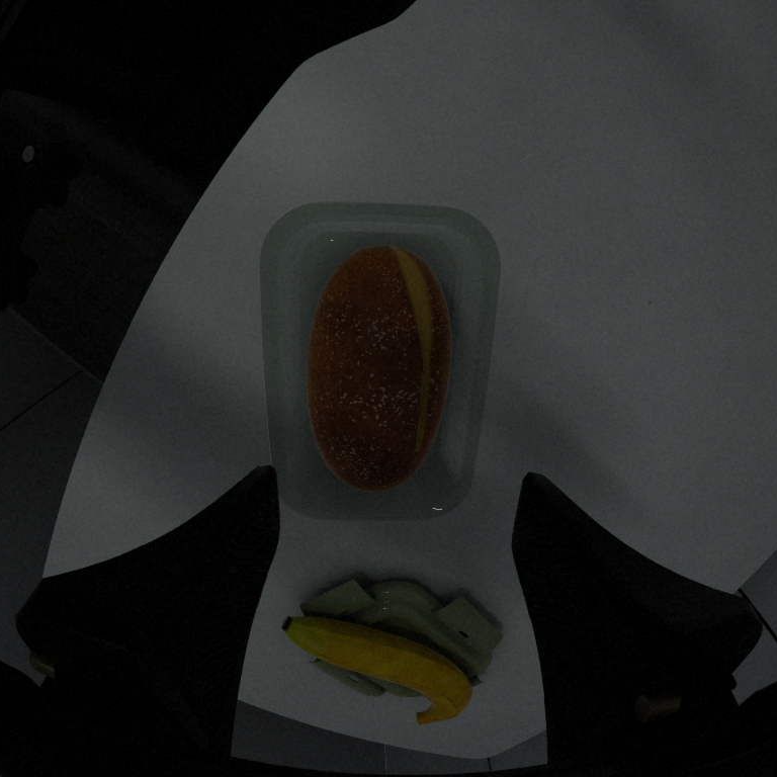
Would moving the gripper 3 cm in its pointing direction leave it still before the yellow banana seen at <324, 635>?
A) Yes
B) No
-> A
By how much, and which way, is the yellow banana seen at <324, 635> off to the side of the gripper?
A) right 4 cm
B) left 4 cm
-> B
How far are the fingers' ends from the brown bread seen at <355, 376>?
A) 7 cm
B) 2 cm
C) 3 cm
D) 1 cm
-> A
Does the spot at <261, 679> appear on the right-hand side relative to the gripper?
A) Yes
B) No
-> B
I want to know how far the spot at <261, 679> is from the camera.
A) 49 cm
B) 34 cm
C) 24 cm
-> B
